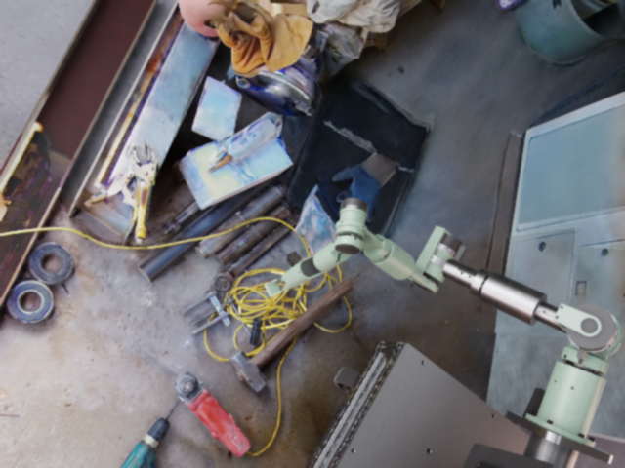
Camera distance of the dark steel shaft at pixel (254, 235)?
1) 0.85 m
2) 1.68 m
2
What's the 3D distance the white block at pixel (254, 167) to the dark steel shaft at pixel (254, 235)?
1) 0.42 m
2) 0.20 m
2
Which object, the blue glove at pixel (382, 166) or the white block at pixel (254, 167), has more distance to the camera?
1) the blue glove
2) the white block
1
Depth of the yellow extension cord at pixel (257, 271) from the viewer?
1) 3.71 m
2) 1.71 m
2
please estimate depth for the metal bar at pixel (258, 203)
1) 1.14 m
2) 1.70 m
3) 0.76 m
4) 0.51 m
2
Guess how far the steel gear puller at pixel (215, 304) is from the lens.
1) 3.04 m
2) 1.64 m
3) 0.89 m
2
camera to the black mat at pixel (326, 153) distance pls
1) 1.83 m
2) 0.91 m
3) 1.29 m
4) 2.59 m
1
